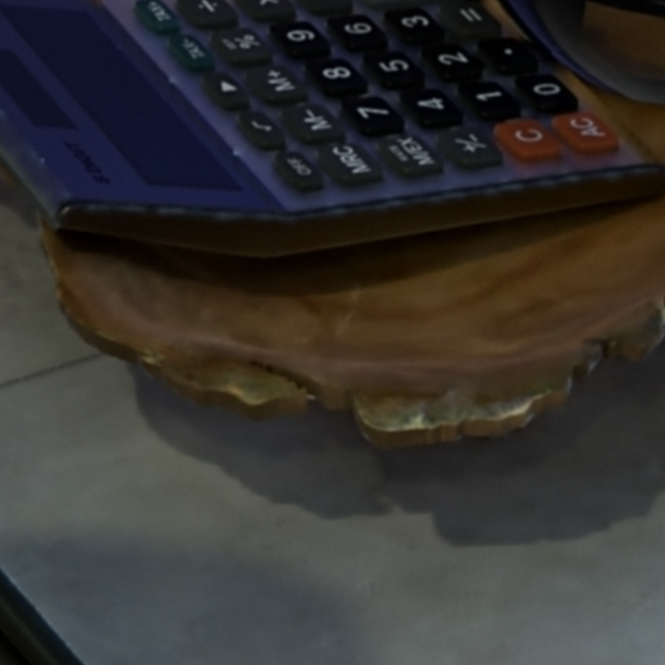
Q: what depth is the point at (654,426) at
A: approximately 90.7 centimetres
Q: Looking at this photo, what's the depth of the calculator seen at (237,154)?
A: approximately 91.2 centimetres
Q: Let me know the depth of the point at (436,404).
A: approximately 83.7 centimetres
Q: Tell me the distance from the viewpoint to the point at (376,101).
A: approximately 93.5 centimetres
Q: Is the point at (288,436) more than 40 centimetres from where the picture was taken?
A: yes
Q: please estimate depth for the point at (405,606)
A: approximately 86.3 centimetres
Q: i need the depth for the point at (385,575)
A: approximately 87.1 centimetres
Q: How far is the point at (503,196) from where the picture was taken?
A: approximately 91.4 centimetres
